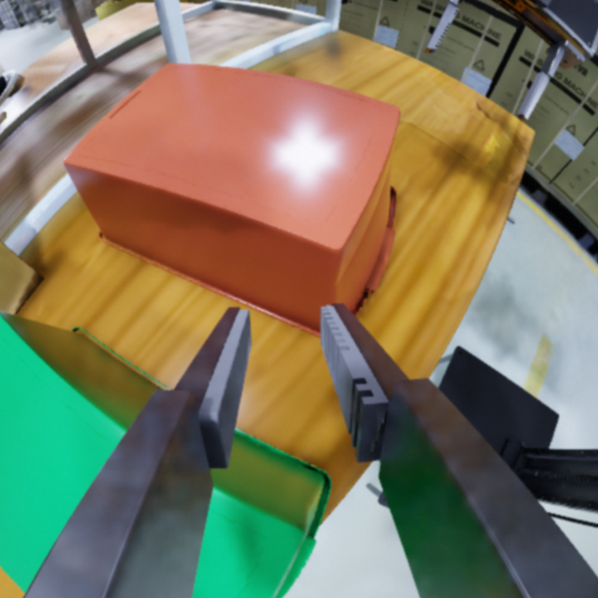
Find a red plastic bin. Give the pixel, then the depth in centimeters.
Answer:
[273,210], 20.1 centimeters

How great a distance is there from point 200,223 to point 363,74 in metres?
0.505

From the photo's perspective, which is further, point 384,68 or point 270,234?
point 384,68

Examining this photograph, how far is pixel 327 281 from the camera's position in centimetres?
22.5

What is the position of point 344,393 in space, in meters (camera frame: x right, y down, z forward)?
(0.009, 0.018, 0.059)

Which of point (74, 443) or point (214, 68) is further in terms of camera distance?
point (214, 68)

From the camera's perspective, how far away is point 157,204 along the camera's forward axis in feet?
0.743

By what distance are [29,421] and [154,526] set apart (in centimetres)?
21.3

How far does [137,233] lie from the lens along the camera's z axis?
11.40 inches

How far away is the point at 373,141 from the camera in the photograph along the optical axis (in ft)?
0.757

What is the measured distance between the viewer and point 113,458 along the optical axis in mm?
26

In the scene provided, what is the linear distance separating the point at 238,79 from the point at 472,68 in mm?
1760

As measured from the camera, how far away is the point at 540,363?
1.162 m

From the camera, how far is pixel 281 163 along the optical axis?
217mm

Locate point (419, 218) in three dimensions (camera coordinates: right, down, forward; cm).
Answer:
(15.3, -10.2, 37.1)

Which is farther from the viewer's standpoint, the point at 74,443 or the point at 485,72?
the point at 485,72

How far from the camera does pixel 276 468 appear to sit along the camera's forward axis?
0.222m

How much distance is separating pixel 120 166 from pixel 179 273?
141 millimetres
